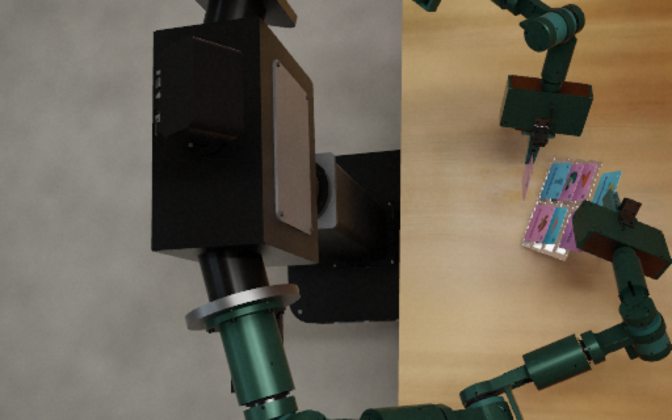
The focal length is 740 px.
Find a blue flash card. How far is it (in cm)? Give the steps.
Pixel: (559, 219)
Edge pixels: (548, 243), (562, 207)
Size in the image = sqrt((562 - 548)^2 + (243 - 207)^2) = 39 px
Actual size: about 7.8 cm
Distance from the camera = focal length * actual size / size in the image = 740 * 7.8 / 39 = 148.0 cm
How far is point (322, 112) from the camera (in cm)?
254.5
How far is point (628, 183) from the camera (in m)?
1.560
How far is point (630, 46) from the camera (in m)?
1.605
